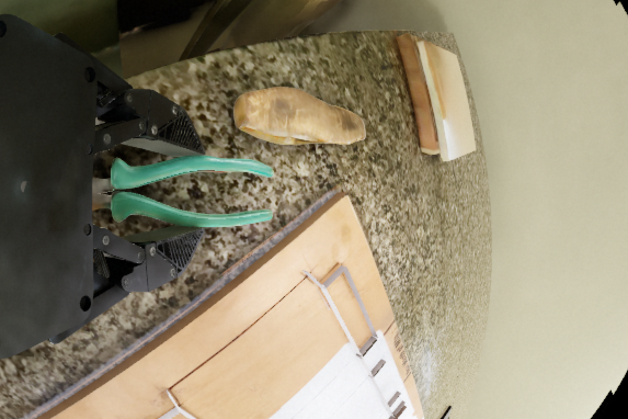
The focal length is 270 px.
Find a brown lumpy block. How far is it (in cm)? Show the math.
Position in the image: (318, 117)
Edge pixels: (299, 89), (299, 144)
Apparent span = 144 - 89 = 55 px
Actual span ≈ 5.1 cm
Depth = focal length · actual span / apparent span = 270 · 5.1 / 55 = 25.0 cm
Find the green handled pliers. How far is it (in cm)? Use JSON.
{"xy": [120, 178], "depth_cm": 15.9}
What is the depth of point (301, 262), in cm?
25.0
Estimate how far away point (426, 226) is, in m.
0.409
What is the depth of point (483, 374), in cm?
92.9
